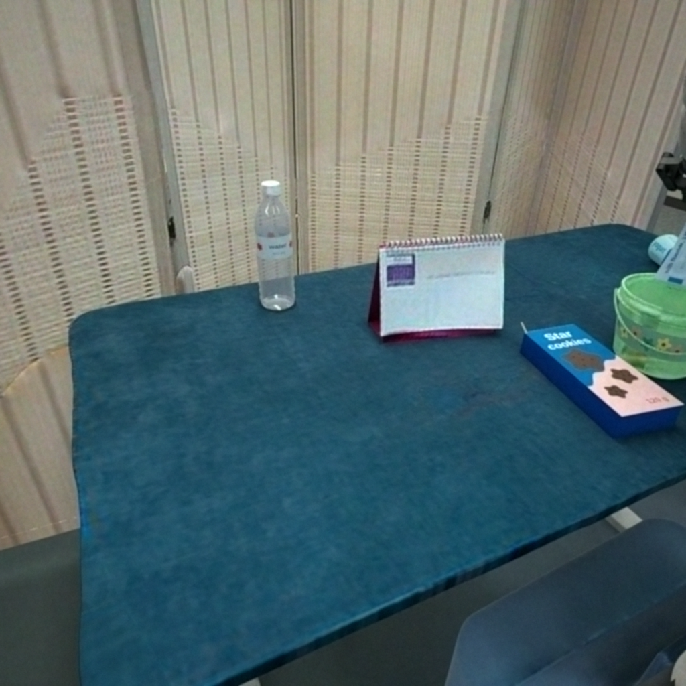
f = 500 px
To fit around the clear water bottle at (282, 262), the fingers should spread 63mm.
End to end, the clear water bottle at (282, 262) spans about 196mm.
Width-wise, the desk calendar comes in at 218mm.
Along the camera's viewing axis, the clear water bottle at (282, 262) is 870mm out.
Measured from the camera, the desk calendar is 812mm away.
